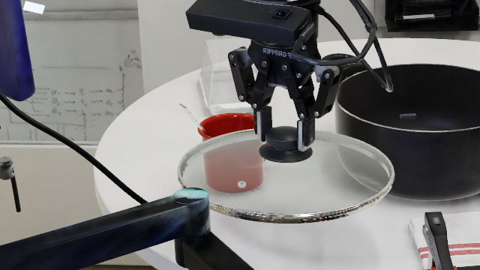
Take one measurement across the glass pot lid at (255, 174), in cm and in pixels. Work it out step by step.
Actual size ≈ 24.4 cm
Edges: (177, 174), (394, 174)
Size in the image = 394 − 177 = 217 px
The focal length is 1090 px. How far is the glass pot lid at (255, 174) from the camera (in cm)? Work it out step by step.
Depth = focal length × actual size / size in the image = 1090 × 24.4 / 217 = 122.6 cm
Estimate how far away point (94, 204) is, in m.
2.633
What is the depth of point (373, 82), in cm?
154.3
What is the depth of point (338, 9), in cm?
260.6
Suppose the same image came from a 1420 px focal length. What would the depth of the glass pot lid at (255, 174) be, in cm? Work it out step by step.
Depth = focal length × actual size / size in the image = 1420 × 24.4 / 217 = 159.7 cm
